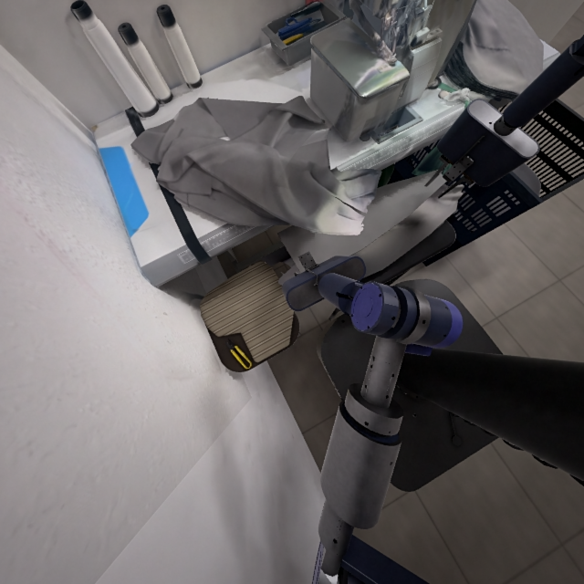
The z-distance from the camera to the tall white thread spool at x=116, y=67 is four hundred forty millimetres.
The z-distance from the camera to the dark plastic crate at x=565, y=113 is six hundred seventy-three millimetres.
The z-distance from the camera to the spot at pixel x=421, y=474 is five hundred ninety millimetres.
